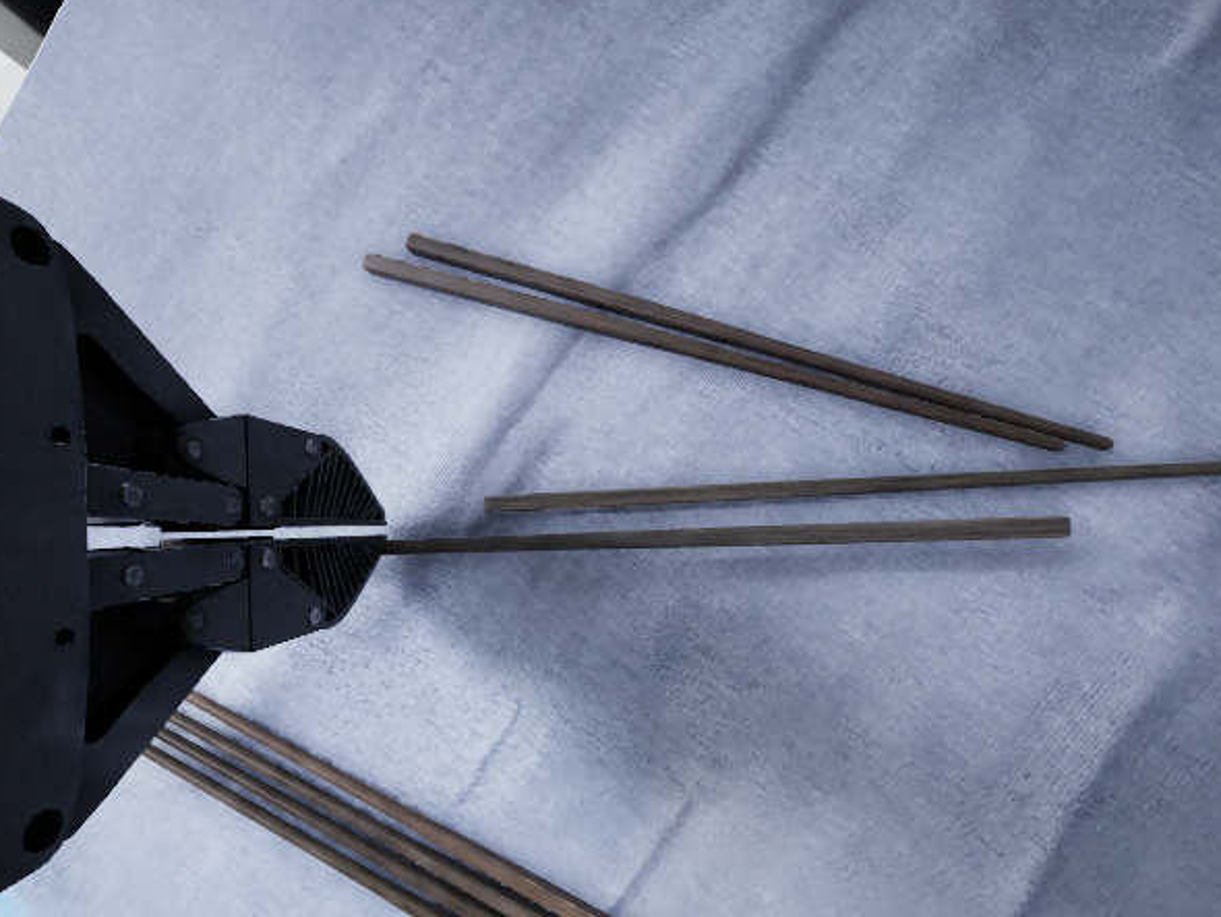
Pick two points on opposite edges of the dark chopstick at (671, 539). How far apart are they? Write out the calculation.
Actual span: about 20.4 cm
Endpoints: (377, 549), (1069, 526)
Span in pixels = sqrt((1069 - 377)^2 + (549 - 526)^2) = 692 px
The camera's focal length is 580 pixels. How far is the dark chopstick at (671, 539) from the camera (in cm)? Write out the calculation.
Distance = focal length * actual span / span in pixels = 580 * 20.4 / 692 = 17.1 cm
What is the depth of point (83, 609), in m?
0.072
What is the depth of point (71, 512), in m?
0.071
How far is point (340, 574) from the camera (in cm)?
16.5
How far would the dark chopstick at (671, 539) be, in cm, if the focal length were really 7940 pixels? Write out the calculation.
Distance = focal length * actual span / span in pixels = 7940 * 20.4 / 692 = 234.1 cm
